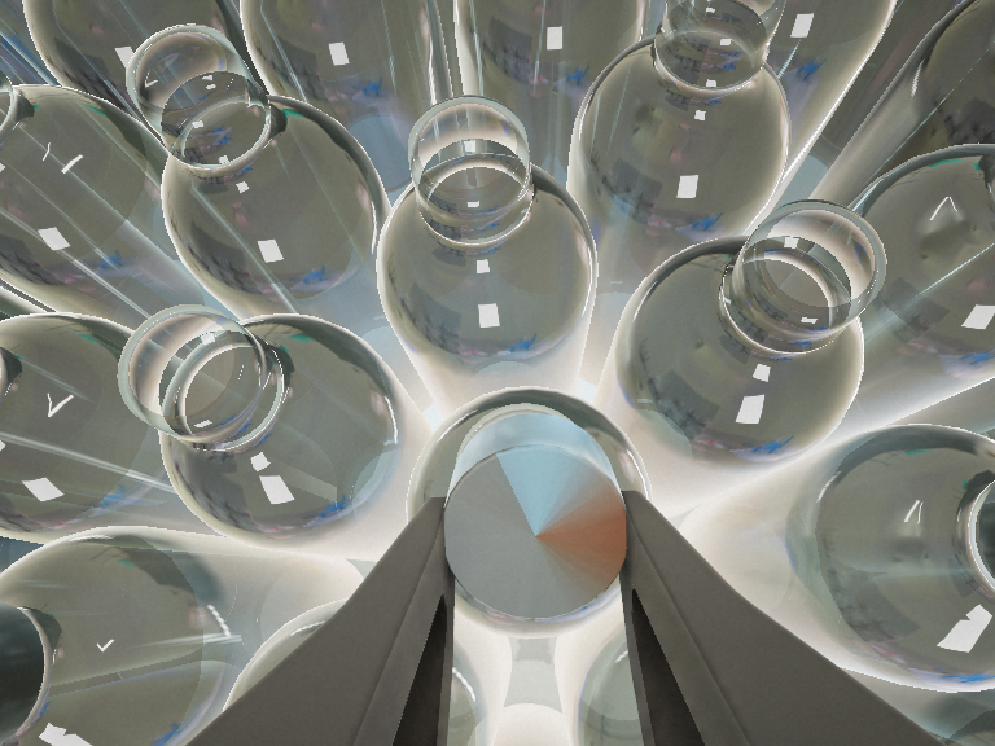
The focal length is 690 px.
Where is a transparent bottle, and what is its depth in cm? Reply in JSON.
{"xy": [731, 315], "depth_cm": 14.2}
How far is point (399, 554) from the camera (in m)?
0.09
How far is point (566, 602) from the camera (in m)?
0.10
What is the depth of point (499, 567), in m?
0.10
